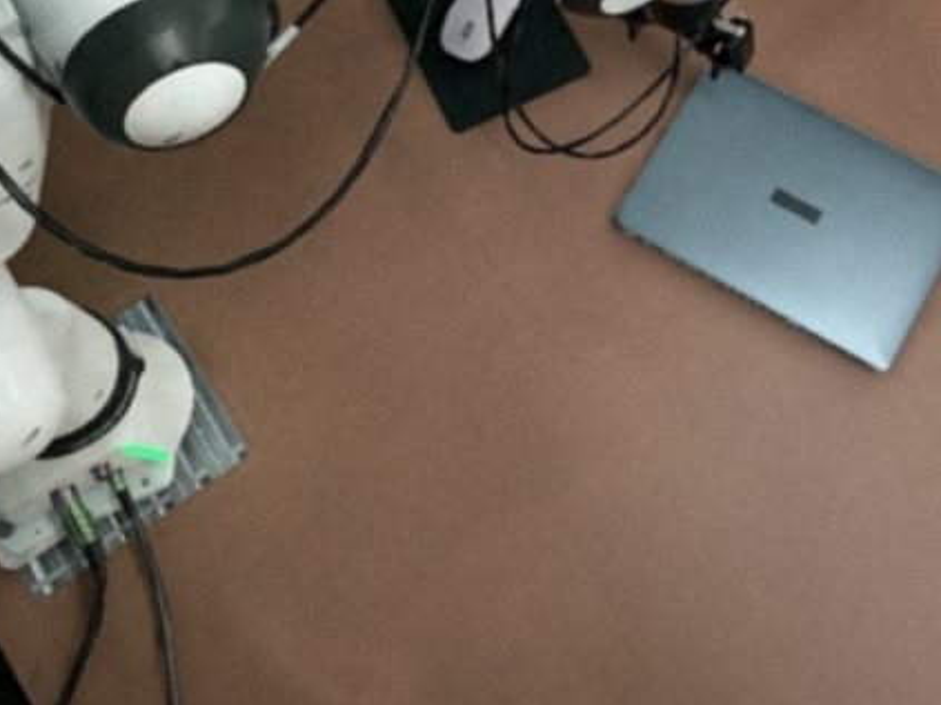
the laptop at (726, 214) span across: 0.21 m.
true length of the laptop at (726, 214): 0.30 m.
the laptop at (726, 214) depth (from camera): 1.25 m.
